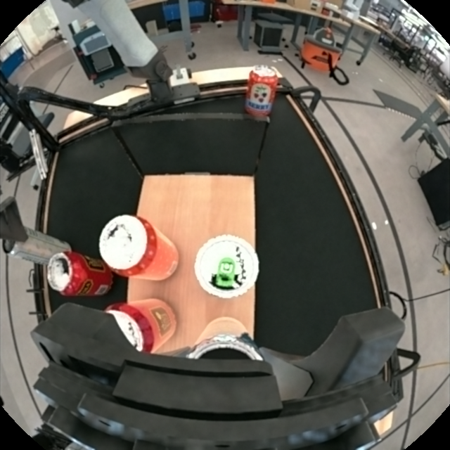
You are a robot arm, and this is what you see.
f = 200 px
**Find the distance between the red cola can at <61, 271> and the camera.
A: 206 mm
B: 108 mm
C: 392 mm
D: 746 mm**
A

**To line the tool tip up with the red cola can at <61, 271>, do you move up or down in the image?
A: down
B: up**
B

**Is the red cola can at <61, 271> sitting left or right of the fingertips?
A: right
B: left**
B

